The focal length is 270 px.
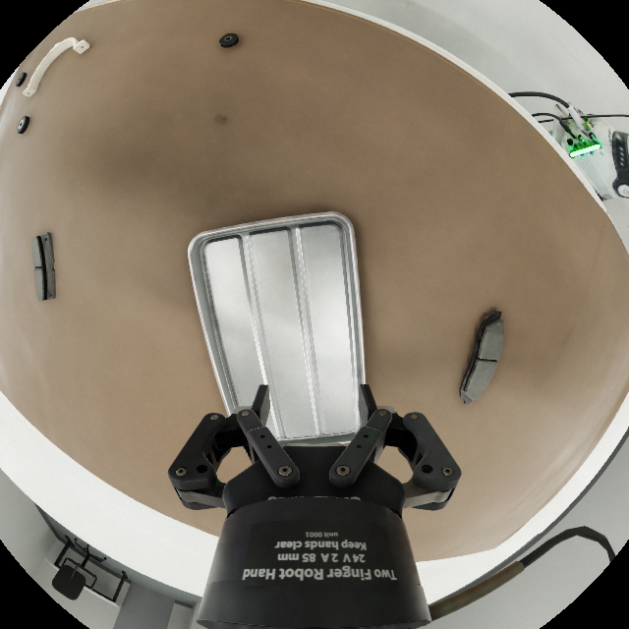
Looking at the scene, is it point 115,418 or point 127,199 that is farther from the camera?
point 115,418

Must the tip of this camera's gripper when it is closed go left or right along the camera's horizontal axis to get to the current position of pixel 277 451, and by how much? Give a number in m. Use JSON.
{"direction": "left", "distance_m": 0.017}

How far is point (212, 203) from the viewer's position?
8.66 inches

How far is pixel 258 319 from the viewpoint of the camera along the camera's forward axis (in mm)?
243

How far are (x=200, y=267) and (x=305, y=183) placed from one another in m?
0.12

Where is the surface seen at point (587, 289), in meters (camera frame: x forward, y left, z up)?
(0.247, -0.408, 0.037)

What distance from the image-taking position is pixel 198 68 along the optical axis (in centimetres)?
17.7

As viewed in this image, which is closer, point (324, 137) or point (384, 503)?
point (384, 503)

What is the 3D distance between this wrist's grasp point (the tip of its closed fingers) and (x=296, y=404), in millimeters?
72

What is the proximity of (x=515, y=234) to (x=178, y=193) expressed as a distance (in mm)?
359

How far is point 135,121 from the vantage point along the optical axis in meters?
0.19

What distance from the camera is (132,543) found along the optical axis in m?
0.40

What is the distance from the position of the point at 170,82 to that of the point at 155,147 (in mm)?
85

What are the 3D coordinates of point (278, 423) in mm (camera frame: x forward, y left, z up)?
(273, 39, -119)

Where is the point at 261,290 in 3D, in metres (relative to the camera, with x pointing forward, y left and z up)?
(0.234, 0.047, 0.021)

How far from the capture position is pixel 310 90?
0.634 feet

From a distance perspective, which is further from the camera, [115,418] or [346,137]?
[115,418]

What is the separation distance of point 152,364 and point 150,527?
434 millimetres

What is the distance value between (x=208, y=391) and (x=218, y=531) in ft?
1.02

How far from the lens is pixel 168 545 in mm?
378

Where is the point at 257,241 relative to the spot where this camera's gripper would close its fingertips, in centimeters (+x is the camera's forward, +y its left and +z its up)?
(1.8, 5.0, 12.4)

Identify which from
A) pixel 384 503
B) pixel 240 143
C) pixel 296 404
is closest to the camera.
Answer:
pixel 384 503

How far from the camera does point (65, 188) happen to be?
199mm

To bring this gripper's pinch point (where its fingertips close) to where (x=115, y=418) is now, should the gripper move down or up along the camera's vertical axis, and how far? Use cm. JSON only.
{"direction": "down", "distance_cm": 8.4}

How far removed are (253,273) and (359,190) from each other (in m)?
0.12

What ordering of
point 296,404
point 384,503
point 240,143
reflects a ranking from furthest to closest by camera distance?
point 296,404 > point 240,143 > point 384,503

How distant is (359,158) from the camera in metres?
0.21
